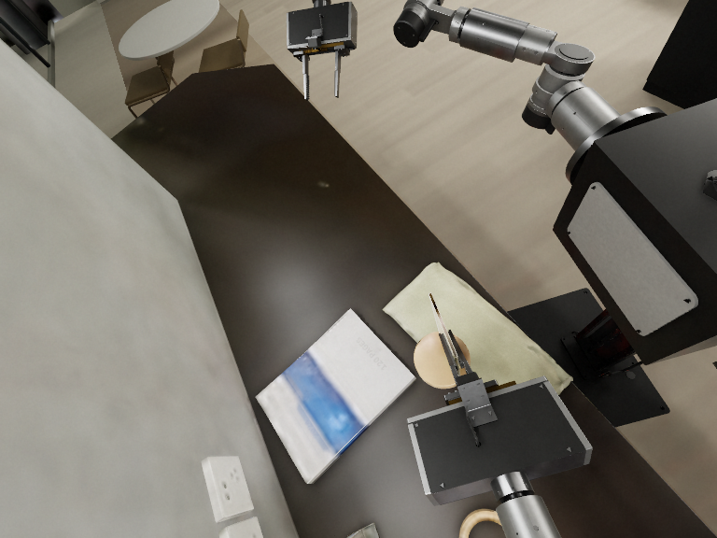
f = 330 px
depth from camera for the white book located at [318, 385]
29.2 inches
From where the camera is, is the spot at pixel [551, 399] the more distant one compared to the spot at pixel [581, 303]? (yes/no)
No
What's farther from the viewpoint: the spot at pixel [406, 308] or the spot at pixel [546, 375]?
The spot at pixel [406, 308]
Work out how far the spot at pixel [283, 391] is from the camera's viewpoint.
29.6 inches
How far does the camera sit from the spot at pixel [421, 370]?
24.2 inches
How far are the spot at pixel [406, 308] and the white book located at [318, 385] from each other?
10.4 inches
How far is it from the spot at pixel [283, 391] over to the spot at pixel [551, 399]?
22.4 inches
